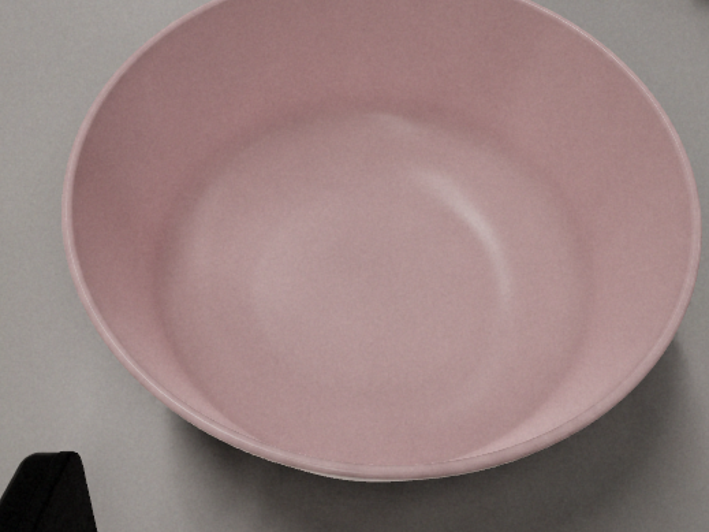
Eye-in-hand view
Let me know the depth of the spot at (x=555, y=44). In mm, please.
164 millimetres.
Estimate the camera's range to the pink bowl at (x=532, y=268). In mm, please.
176 millimetres.
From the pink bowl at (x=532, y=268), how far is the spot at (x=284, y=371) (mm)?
64 millimetres.
